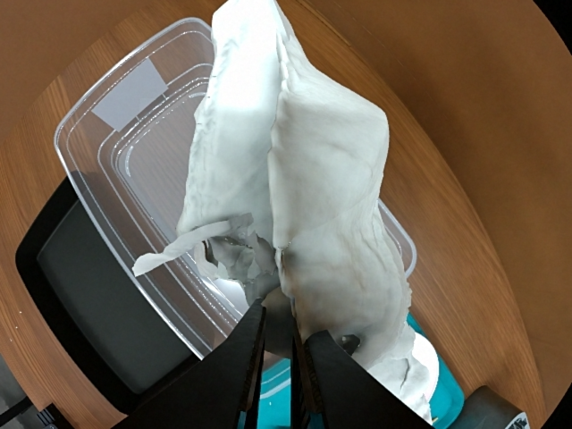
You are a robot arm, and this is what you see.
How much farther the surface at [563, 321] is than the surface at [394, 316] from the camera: 14 cm.
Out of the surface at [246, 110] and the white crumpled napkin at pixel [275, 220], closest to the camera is the white crumpled napkin at pixel [275, 220].
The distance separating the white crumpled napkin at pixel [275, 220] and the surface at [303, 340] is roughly 3 cm.
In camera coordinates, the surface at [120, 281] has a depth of 27 cm.
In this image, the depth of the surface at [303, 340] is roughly 6 cm.
